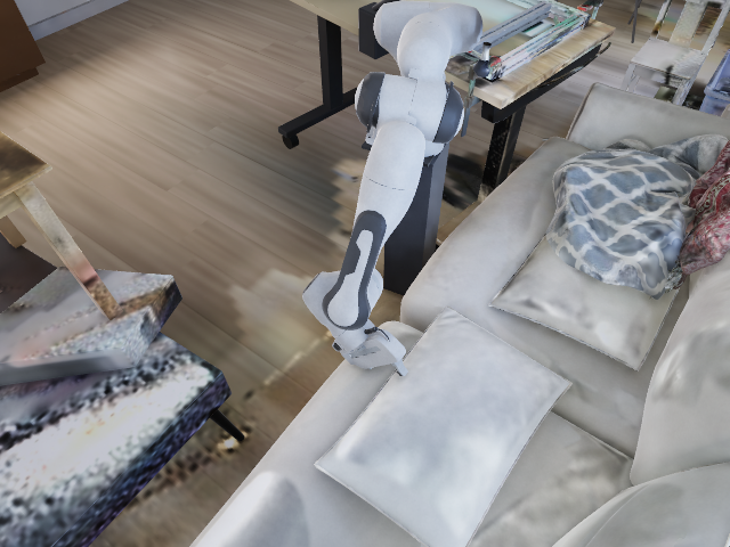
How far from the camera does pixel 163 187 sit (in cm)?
235.3

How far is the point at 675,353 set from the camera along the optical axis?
106.8cm

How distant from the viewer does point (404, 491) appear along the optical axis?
1015 mm

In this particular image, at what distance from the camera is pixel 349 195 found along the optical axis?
230.4cm

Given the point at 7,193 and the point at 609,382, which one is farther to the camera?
the point at 609,382

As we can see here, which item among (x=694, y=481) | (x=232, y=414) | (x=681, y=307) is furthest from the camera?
(x=232, y=414)

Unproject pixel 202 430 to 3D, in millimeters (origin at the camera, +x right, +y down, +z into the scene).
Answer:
(-503, 485, 1618)

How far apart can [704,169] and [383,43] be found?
3.408ft

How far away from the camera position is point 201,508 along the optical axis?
4.824 feet

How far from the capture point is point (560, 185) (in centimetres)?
153.9

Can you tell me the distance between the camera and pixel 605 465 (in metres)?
1.18

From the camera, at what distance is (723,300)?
3.390 feet

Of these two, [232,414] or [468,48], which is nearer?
[468,48]

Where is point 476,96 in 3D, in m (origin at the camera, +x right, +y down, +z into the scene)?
(0.311, -0.495, 1.462)

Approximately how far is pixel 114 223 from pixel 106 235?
0.07m

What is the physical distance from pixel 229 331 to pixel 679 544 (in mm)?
1438

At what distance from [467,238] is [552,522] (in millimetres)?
766
